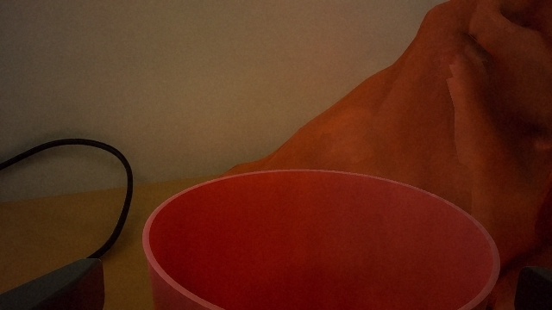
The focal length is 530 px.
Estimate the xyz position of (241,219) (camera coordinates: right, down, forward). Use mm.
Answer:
(-10, 18, 151)

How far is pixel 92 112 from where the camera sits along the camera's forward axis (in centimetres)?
35.7

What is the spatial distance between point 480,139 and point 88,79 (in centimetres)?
25.0

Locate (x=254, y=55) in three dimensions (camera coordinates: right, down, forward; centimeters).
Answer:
(-1.7, -7.6, 40.0)

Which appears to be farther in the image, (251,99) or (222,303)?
(251,99)

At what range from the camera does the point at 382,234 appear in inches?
5.94

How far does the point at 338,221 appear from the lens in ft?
0.51

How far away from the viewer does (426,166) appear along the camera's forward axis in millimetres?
229

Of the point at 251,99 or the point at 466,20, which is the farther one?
the point at 251,99

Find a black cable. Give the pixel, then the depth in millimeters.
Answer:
(31, 151), 336 millimeters

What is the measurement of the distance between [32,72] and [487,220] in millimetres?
278

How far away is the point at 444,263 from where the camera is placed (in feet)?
0.44

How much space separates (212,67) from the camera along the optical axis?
38.8cm

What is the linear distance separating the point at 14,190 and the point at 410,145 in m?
0.26

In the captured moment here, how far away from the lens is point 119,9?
345mm

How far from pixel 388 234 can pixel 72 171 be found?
10.79 inches

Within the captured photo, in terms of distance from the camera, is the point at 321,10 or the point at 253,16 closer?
the point at 253,16

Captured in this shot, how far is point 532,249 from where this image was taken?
227mm
